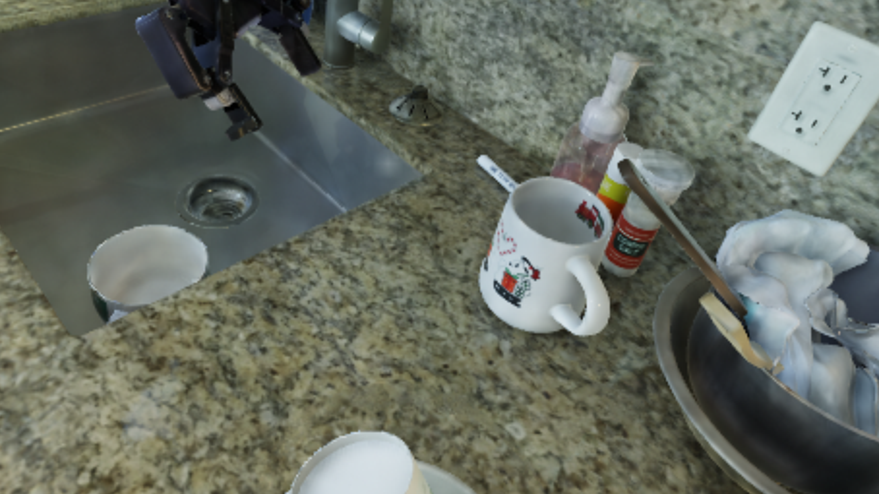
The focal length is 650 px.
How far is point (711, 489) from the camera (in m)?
0.48
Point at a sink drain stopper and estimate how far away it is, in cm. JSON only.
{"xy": [407, 111], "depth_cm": 79.9}
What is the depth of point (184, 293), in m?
0.55
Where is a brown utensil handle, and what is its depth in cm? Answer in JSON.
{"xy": [699, 260], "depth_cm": 42.5}
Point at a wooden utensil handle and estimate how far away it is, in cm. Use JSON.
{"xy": [711, 301], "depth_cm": 34.0}
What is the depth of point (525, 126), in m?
0.76
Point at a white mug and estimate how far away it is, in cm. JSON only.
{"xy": [523, 262], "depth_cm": 52.4}
